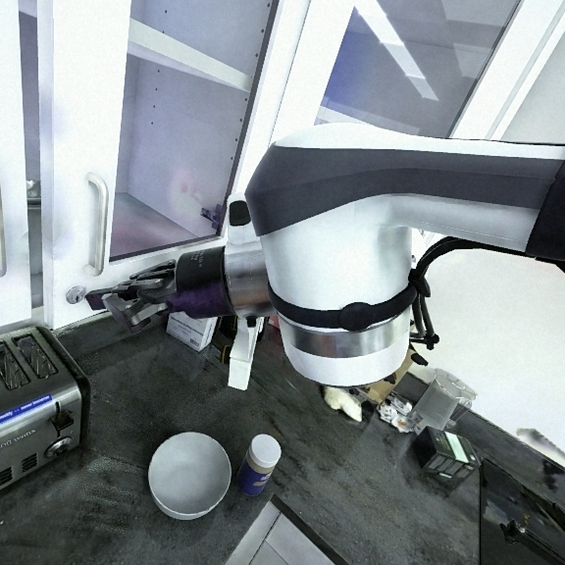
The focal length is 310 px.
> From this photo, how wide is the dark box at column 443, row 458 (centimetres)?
12.3 centimeters.
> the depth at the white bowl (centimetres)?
71.3 centimeters.
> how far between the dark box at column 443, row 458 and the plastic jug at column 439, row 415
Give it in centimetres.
15.8 centimeters.
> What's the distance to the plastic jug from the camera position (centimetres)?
101.1 centimeters.
